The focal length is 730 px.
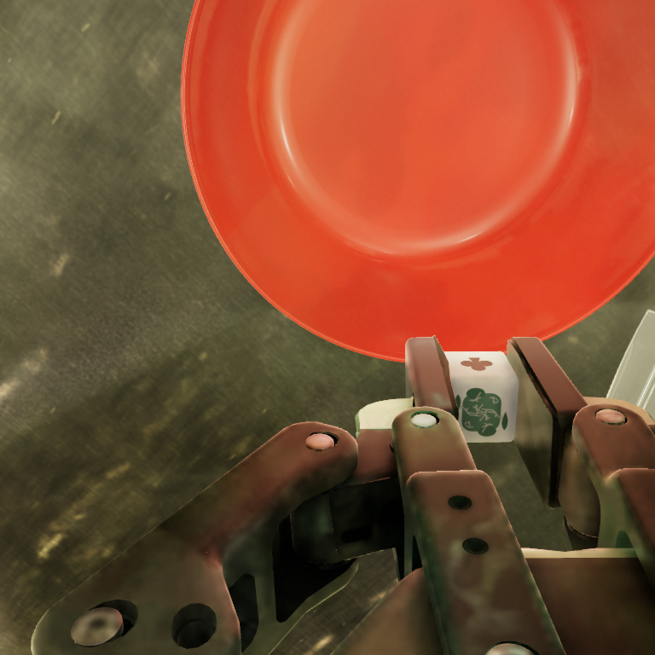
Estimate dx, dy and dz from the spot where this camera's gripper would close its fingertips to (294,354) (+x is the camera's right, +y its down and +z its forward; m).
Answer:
(-0.044, -0.003, 0.066)

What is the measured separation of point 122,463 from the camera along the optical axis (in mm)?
256

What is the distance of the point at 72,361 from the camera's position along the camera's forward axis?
24.2cm

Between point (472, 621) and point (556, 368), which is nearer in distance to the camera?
point (472, 621)

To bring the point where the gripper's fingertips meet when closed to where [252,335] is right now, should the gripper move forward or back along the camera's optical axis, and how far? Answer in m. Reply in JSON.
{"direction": "forward", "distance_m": 0.064}

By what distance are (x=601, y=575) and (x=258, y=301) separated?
0.509ft

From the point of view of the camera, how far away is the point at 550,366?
152mm

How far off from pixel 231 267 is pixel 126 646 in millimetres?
156

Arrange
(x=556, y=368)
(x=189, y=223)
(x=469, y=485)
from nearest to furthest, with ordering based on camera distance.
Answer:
(x=469, y=485), (x=556, y=368), (x=189, y=223)

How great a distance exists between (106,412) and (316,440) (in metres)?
0.147

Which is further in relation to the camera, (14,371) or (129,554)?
(14,371)

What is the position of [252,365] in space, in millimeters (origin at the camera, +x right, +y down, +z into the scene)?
(-24, 12, 241)

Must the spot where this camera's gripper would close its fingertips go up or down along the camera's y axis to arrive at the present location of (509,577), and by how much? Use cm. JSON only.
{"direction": "down", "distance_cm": 1.7}

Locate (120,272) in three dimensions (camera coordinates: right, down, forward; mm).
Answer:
(-65, -17, 230)

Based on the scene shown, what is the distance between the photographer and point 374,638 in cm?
8.5

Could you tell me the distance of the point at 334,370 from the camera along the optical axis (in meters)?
0.241

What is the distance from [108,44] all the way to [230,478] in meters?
0.146

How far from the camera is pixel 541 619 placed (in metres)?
0.079

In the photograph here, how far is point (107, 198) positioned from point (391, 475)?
0.460ft

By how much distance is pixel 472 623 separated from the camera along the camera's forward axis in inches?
3.08

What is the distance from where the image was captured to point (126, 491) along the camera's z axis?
26.0cm

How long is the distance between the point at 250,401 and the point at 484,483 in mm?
151

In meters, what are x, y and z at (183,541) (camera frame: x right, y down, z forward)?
(-0.019, 0.029, 0.099)

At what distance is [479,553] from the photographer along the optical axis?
88mm

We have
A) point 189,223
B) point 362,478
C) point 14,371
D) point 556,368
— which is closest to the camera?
point 362,478

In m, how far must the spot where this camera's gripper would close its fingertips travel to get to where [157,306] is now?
0.109

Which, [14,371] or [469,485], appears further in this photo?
[14,371]
